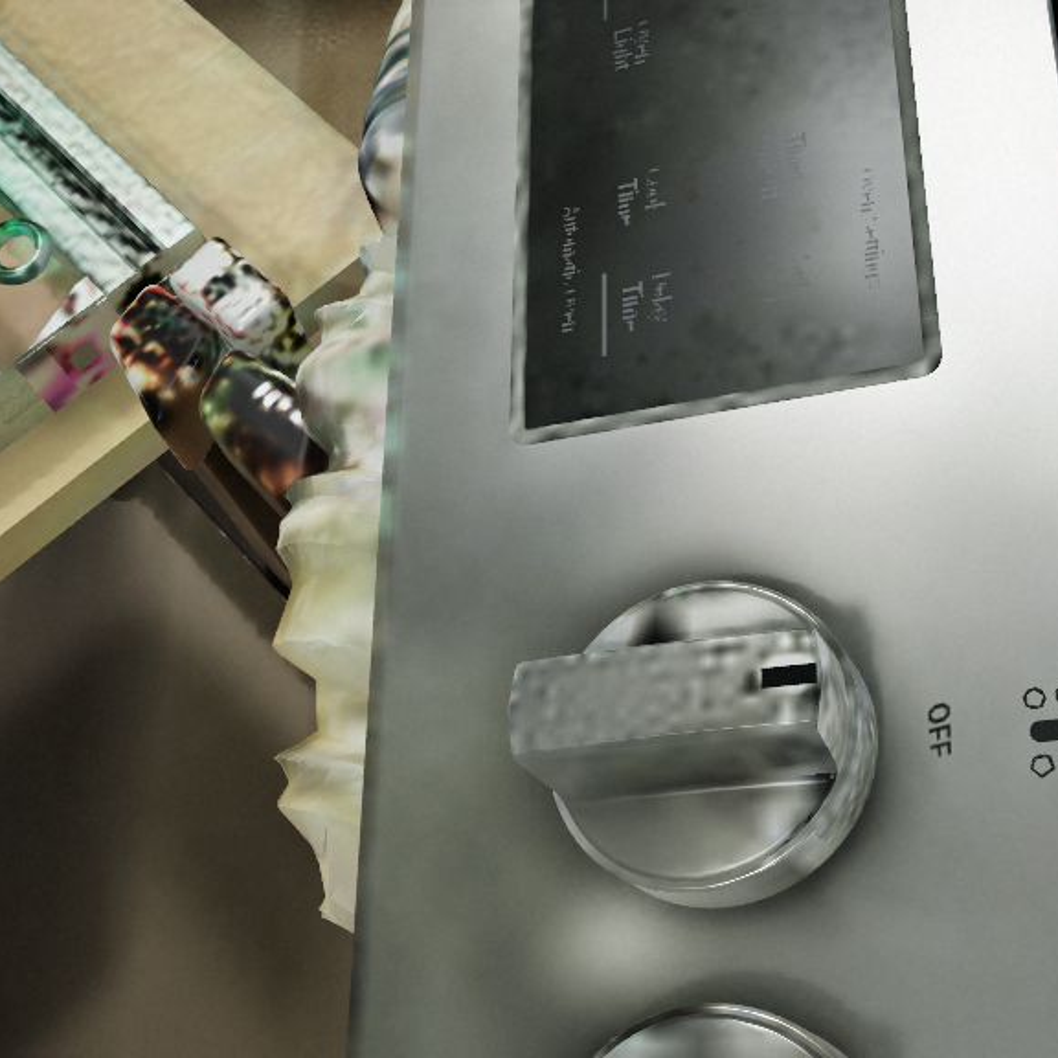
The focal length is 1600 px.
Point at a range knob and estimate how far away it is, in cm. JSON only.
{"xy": [765, 735], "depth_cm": 22.2}
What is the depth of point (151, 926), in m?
1.179
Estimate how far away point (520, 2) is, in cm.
34.6
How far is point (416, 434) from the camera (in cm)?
31.0
